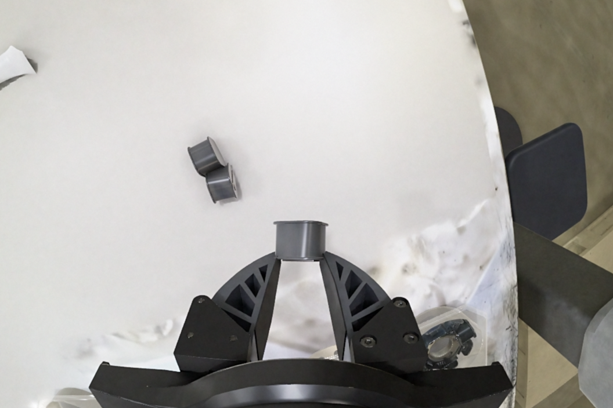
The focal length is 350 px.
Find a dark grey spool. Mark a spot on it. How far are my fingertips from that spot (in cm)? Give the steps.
Where the fingertips would meet: at (300, 247), depth ~ 18.6 cm
Dark grey spool: at (294, 243), depth ~ 17.4 cm
Ahead = object depth - fingertip depth = 17.4 - 18.6 = -1.2 cm
Right of the fingertips ~ -0.3 cm
Down from the fingertips ~ -0.5 cm
Distance = sqrt(ahead**2 + right**2 + down**2) = sqrt((-1.2)**2 + (-0.3)**2 + (-0.5)**2) = 1.3 cm
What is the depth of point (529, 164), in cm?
74.4
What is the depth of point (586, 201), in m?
0.80
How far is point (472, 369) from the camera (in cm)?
9.8
